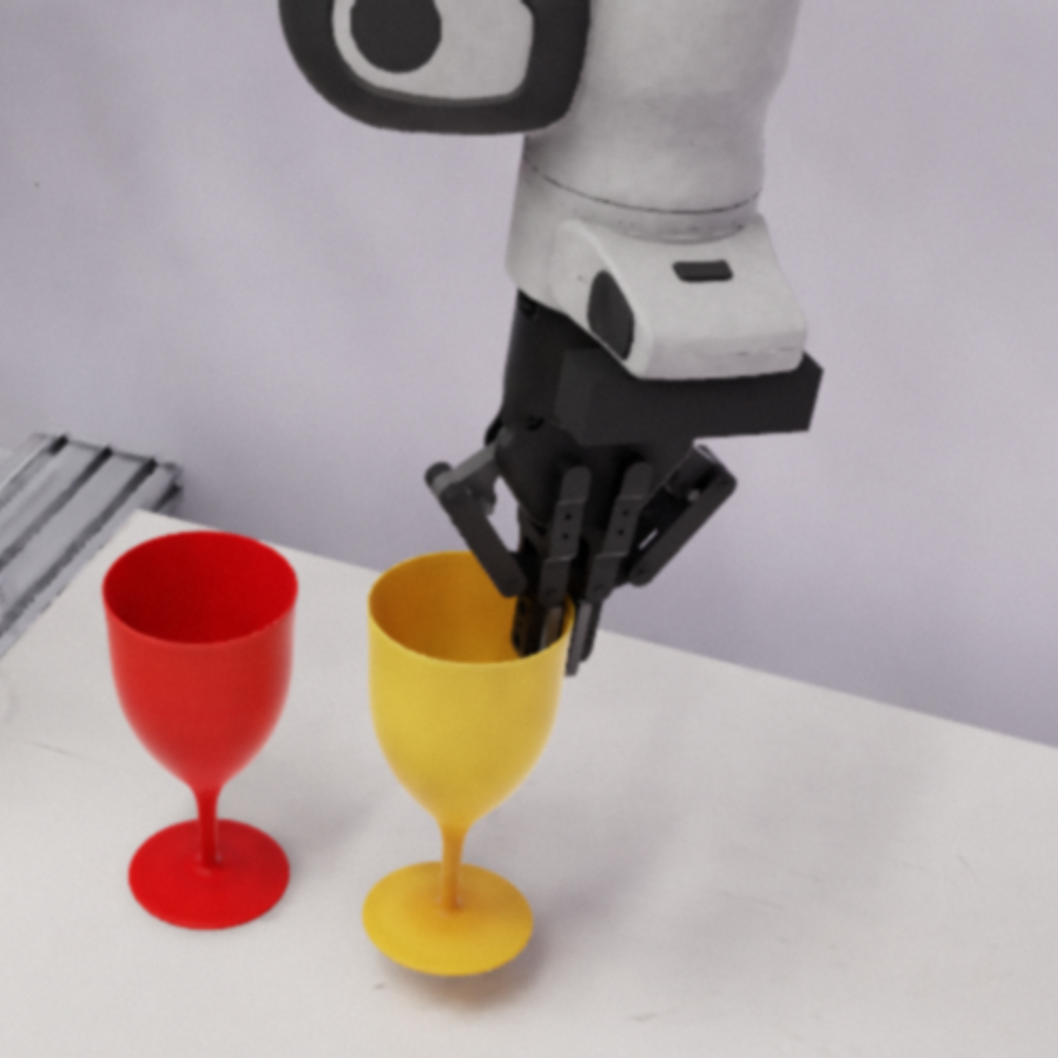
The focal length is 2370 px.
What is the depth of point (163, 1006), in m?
1.04
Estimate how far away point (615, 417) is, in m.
0.82
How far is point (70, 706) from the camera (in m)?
1.21
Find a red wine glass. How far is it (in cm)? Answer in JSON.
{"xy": [186, 647], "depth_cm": 97.5}
